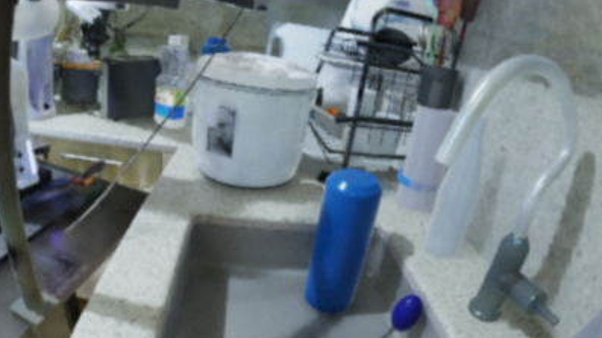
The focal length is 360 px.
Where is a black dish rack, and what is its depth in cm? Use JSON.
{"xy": [311, 144], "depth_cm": 96.4}
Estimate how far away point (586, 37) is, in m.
0.39
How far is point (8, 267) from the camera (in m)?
0.40
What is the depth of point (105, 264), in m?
1.02
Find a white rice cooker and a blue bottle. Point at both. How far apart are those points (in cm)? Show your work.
White rice cooker: pixel (243, 135), depth ≈ 67.4 cm
Blue bottle: pixel (343, 250), depth ≈ 53.1 cm
Difference in the image plane ≈ 25.2 cm
Depth difference = 67.4 - 53.1 = 14.3 cm
Total distance = √(difference in the image plane² + depth difference²) = √(25.2² + 14.3²) = 29.0 cm
